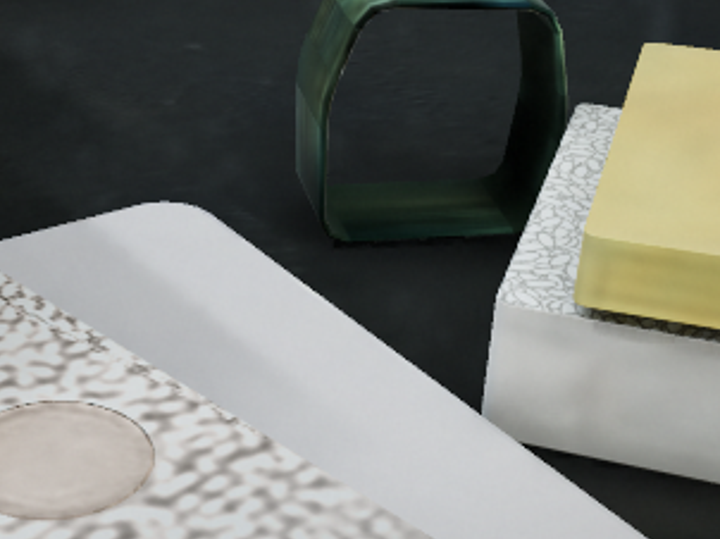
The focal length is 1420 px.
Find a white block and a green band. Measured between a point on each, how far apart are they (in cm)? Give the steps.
White block: pixel (13, 528), depth: about 12.8 cm
Green band: pixel (497, 206), depth: about 24.4 cm
Difference in the image plane: about 7.6 cm
Depth difference = 24.4 - 12.8 = 11.6 cm
Straight-line distance = sqrt(difference in the image plane^2 + depth difference^2) = sqrt(7.6^2 + 11.6^2) = 13.9 cm
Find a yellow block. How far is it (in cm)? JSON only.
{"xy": [685, 175], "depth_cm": 18.4}
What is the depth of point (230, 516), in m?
0.130
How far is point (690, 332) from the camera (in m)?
0.174
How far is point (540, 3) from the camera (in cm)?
21.8
